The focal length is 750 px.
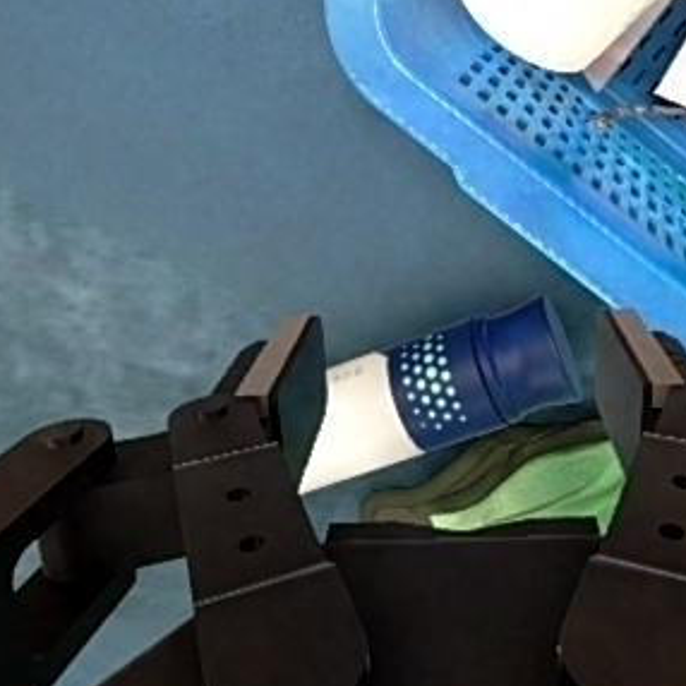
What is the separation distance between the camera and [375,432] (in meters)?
0.317

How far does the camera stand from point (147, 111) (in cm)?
34.1

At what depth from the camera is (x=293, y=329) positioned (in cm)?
14.5

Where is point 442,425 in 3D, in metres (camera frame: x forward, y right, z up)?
(0.309, 0.042, -0.033)

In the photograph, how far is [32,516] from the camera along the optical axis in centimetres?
9.8

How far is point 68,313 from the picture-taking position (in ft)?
1.282

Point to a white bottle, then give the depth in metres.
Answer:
(377, 396), 0.315 metres

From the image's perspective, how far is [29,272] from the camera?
0.387 metres

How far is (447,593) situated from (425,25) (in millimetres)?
193

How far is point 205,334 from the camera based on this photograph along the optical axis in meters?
0.377

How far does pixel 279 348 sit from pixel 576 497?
0.238m

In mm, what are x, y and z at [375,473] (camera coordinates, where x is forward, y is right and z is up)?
(384, 18, -64)

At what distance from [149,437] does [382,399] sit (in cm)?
19.9

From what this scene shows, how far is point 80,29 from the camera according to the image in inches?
13.17
